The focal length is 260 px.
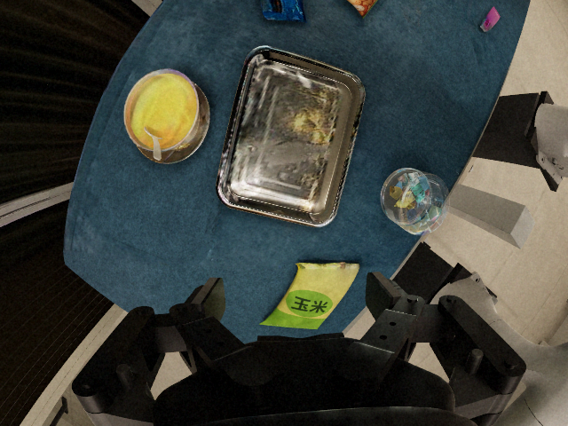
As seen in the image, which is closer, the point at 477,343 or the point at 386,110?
the point at 477,343

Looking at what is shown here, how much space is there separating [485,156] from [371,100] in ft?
1.88

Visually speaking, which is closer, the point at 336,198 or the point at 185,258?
the point at 336,198

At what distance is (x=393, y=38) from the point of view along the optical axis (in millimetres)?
337

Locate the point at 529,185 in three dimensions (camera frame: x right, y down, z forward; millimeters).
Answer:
(1661, -183, 1154)

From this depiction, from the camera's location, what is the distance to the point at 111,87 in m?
0.34

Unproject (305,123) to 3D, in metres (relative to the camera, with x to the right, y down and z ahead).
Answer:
(0.034, -0.138, 0.377)

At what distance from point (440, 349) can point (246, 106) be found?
0.38 metres

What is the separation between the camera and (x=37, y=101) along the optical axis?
0.31m

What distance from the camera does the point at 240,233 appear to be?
42.4 centimetres

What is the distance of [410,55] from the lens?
1.132 feet

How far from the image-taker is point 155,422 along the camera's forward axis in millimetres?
43

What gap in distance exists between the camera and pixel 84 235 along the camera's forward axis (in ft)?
1.37

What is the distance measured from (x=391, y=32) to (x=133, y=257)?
2.062ft

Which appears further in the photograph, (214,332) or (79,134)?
(79,134)

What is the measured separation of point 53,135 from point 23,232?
0.807ft

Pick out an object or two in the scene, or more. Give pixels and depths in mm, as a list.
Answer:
- clear plastic jar (427, 209): 352 mm
- silver tray (307, 108): 371 mm
- yellow green snack bag (312, 303): 427 mm

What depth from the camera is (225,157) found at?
1.221ft
